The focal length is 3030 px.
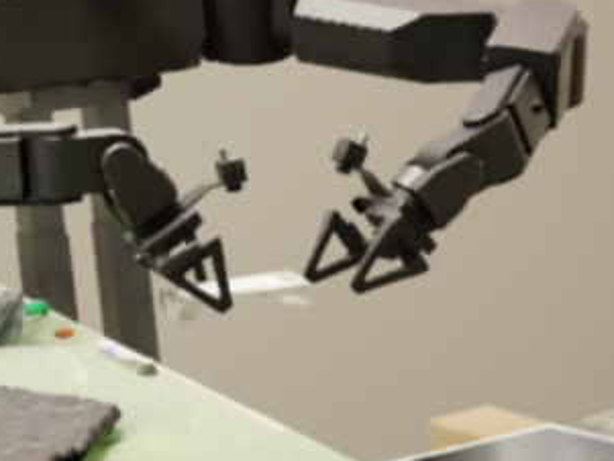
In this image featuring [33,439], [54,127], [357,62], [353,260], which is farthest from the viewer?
[357,62]

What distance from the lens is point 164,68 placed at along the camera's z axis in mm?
3468

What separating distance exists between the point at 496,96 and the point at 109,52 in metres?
0.489

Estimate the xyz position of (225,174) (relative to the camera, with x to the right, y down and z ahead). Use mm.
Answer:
(-82, -56, 3054)

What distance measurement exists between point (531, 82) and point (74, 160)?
55.6 centimetres

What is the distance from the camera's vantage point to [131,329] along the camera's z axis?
11.880ft

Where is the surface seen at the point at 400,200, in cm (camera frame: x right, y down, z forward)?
(9.6, -3.0, 309.7)

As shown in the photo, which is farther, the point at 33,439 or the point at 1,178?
the point at 1,178

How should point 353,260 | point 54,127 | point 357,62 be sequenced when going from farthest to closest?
point 357,62
point 353,260
point 54,127

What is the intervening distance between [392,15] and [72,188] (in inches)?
23.18

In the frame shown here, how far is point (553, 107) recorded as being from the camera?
3.300 m

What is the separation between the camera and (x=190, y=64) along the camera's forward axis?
3.487m

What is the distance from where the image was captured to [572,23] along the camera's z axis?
3360 millimetres

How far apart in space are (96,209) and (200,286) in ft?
1.867

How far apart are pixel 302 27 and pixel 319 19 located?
0.90 inches

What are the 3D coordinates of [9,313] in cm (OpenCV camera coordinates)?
(-29.0, 8.0, 295.9)

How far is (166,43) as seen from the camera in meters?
3.466

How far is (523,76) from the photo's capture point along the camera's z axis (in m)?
3.276

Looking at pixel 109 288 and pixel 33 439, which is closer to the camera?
pixel 33 439

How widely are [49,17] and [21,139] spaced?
441 millimetres

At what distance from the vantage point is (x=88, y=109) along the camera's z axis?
361.1cm

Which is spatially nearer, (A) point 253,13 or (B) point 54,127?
(B) point 54,127

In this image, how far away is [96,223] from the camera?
11.960 ft
